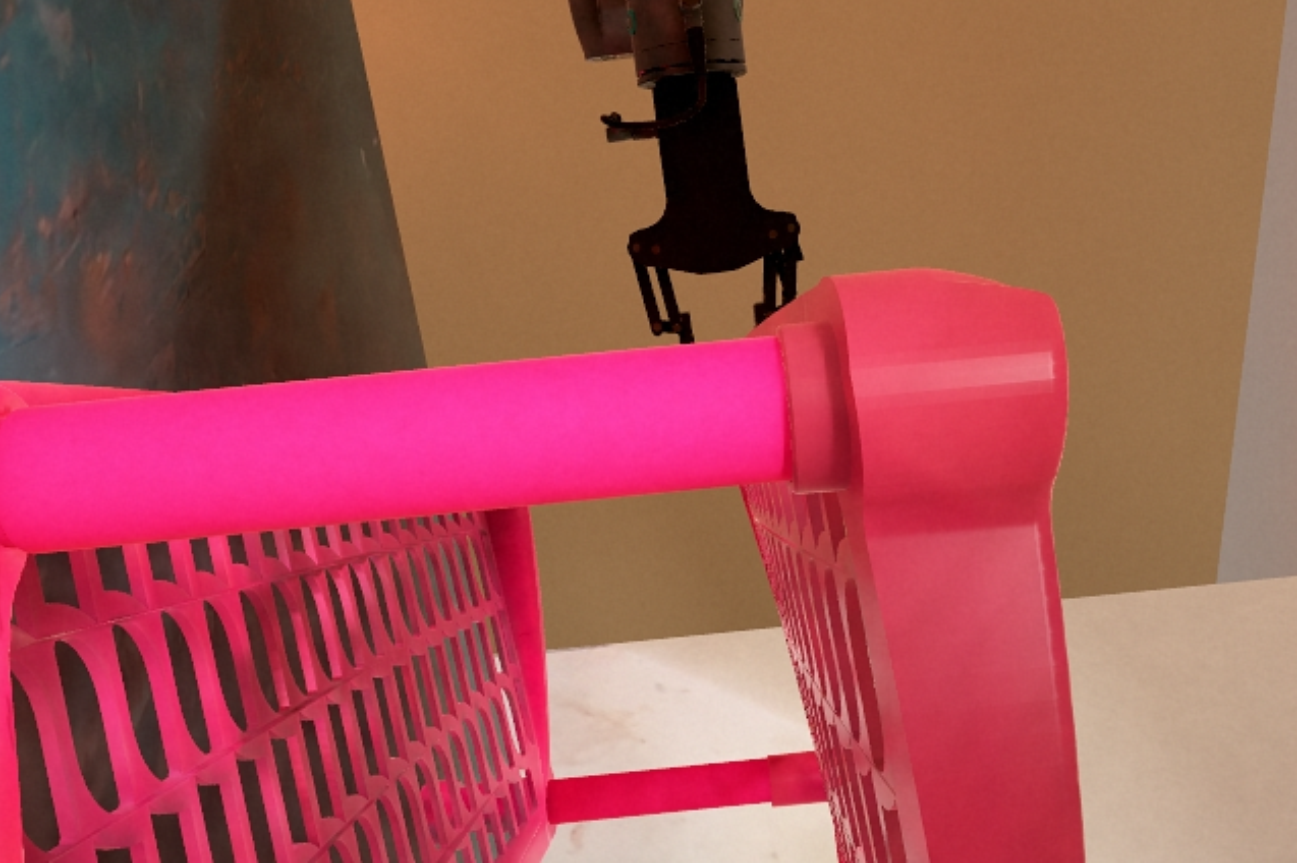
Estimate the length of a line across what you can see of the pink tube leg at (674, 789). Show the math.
Physical size ≈ 13.2 cm
Edge pixels: (545, 802), (769, 780)
Apparent size = √((769 − 545)² + (802 − 780)²) = 225 px
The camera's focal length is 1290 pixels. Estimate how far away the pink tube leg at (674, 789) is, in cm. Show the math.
Distance = focal length × physical size ÷ apparent size = 1290 × 13.2 ÷ 225 = 75.7 cm
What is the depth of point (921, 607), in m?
0.211
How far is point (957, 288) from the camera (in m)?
0.214
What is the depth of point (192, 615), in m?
0.362
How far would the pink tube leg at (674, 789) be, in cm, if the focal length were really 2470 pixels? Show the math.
Distance = focal length × physical size ÷ apparent size = 2470 × 13.2 ÷ 225 = 144.9 cm
